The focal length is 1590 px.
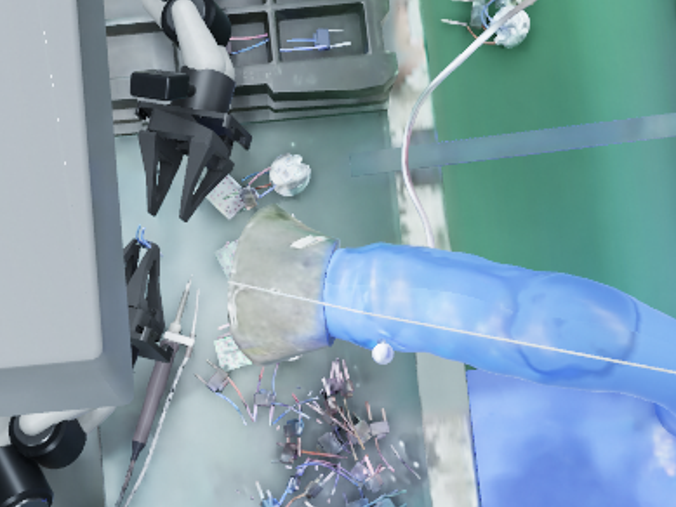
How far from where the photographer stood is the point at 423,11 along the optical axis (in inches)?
68.49

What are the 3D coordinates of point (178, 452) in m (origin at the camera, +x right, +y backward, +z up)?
(-0.165, -1.626, -0.205)

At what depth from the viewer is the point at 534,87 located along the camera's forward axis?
1.731 m

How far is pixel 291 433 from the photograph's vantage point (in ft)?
5.309

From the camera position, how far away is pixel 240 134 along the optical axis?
1.535 m

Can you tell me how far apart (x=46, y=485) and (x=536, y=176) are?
0.627 m

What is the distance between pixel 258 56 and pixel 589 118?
1.191ft

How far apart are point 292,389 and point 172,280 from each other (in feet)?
0.563

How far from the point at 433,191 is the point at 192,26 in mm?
327

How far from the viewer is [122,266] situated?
2.273 ft

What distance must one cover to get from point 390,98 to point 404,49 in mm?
57

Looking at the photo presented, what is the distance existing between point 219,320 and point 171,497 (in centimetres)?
19.1

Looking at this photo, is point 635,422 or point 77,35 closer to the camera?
point 77,35

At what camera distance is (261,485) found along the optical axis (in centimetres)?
162.2

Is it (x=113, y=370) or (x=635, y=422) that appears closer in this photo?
(x=113, y=370)

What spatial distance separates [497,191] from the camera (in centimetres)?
170.2

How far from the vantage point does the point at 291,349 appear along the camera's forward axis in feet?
4.737

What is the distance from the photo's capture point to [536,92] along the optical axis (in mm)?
1730

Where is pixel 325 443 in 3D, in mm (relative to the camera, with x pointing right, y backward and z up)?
(-12, -1621, -195)

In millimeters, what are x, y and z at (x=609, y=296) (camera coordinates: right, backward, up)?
(242, -1425, -38)

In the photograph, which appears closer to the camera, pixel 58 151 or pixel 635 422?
pixel 58 151
